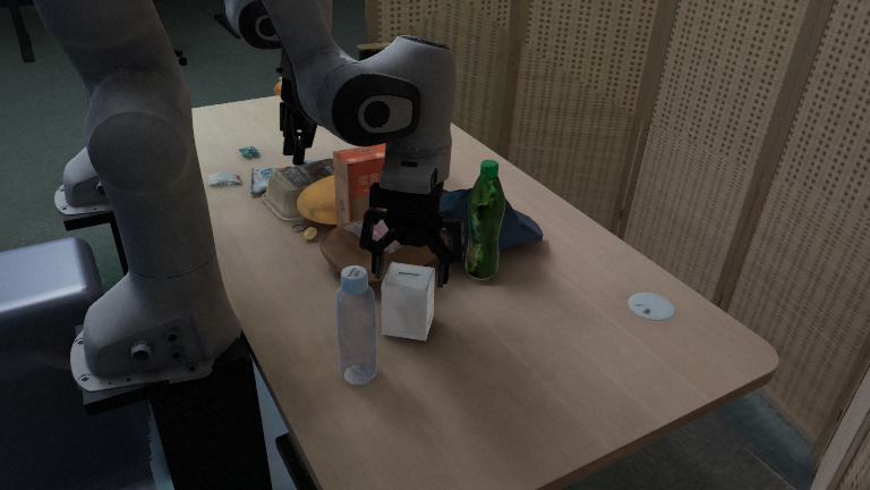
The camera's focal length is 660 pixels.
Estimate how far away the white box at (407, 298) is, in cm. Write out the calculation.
Real size ≈ 10.8 cm
Edge pixels: (406, 337), (409, 264)
Size in pixels = √((409 − 406)² + (337 − 264)²) = 73 px
Depth = focal length × real size ÷ size in pixels = 660 × 10.8 ÷ 73 = 97.6 cm
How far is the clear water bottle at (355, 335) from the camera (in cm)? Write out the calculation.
Real size ≈ 5.2 cm
Edge pixels: (336, 336), (377, 334)
Size in pixels = √((377 − 336)² + (336 − 334)²) = 41 px
Depth = focal length × real size ÷ size in pixels = 660 × 5.2 ÷ 41 = 83.7 cm
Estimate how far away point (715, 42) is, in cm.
186.8
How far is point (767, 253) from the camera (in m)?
1.83
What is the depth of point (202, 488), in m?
1.01
